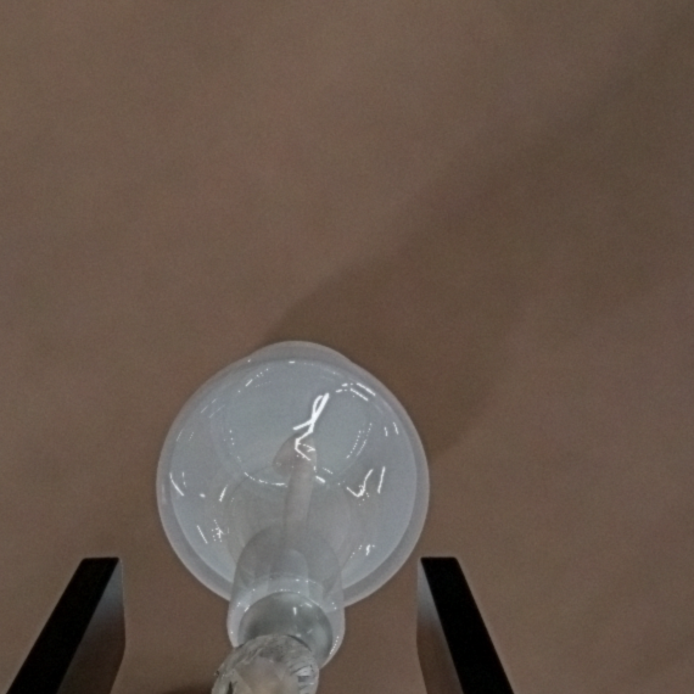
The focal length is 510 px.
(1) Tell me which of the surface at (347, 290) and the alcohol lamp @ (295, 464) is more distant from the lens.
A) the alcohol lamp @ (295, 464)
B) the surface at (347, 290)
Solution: B)
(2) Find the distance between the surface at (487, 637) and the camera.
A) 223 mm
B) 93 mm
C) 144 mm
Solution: B)
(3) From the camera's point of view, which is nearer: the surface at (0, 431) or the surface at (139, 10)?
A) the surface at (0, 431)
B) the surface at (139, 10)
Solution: B)
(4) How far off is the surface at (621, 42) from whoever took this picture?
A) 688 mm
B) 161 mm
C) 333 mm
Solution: B)
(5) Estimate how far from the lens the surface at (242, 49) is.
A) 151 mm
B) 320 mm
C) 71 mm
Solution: A)
